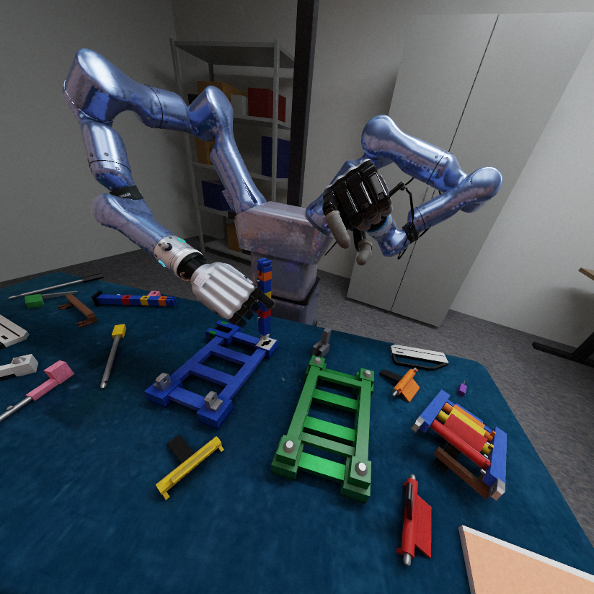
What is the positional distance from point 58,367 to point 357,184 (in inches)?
24.30

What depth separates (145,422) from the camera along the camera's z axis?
422mm

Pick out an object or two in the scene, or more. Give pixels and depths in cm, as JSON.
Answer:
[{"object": "white angular panel", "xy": [3, 327], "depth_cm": 59.8}, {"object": "post", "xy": [151, 299], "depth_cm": 71.3}]

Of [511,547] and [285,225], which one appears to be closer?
[511,547]

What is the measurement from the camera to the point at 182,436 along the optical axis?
400 millimetres

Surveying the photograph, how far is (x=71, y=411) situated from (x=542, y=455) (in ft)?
6.287

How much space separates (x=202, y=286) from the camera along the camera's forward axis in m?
0.414

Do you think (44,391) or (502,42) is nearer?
(44,391)

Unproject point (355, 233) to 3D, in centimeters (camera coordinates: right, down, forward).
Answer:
(10.1, -9.7, 37.0)

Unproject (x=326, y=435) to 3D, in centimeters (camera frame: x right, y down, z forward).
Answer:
(5.8, 24.8, 38.4)

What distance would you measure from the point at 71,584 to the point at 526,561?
55.4 cm

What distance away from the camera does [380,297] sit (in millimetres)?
2088

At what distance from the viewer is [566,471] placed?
0.951 m

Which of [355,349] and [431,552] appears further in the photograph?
[355,349]

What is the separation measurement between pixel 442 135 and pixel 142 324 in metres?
1.925

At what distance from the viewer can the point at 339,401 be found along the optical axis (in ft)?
1.443

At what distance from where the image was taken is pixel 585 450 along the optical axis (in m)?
1.040

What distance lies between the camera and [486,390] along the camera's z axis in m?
0.509
